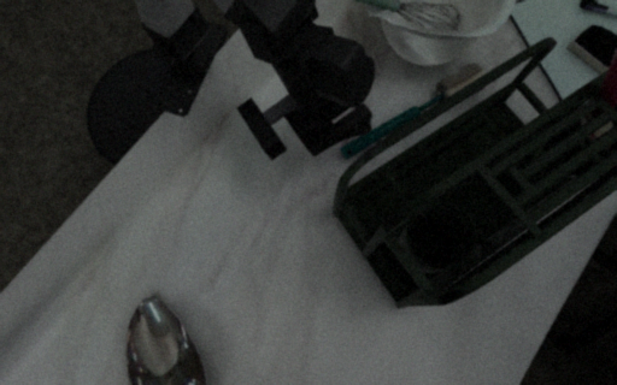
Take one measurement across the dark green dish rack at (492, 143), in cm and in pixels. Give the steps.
Actual size: about 34.4 cm
Opposite edges: (364, 258), (603, 99)
Size in the image = sqrt((603 - 364)^2 + (258 - 99)^2) = 287 px
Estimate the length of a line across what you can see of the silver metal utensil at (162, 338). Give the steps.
Actual size: about 9.8 cm
Opposite edges: (126, 338), (191, 338)
Size in the image = 191 - 126 = 65 px
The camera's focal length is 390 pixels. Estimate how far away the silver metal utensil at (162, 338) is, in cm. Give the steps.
Distance = focal length * actual size / size in the image = 390 * 9.8 / 65 = 58.8 cm
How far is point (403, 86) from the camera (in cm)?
70.2
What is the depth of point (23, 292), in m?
0.618
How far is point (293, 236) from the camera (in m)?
0.632
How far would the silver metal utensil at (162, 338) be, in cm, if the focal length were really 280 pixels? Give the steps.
Distance = focal length * actual size / size in the image = 280 * 9.8 / 65 = 42.2 cm
